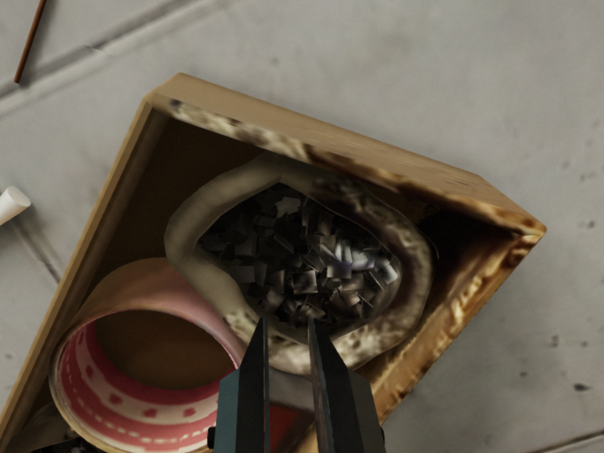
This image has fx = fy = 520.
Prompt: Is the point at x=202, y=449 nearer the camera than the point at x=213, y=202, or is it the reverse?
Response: point at x=213, y=202

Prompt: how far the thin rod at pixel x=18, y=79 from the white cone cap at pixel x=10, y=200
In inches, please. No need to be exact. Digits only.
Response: 2

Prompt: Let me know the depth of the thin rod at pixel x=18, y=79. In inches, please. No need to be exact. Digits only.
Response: 8

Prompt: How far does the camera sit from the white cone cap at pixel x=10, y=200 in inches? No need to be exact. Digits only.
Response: 9

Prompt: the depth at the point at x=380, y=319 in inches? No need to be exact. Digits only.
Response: 9

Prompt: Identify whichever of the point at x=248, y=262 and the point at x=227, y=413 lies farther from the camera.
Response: point at x=248, y=262

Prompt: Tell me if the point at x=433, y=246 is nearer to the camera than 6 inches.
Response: No.

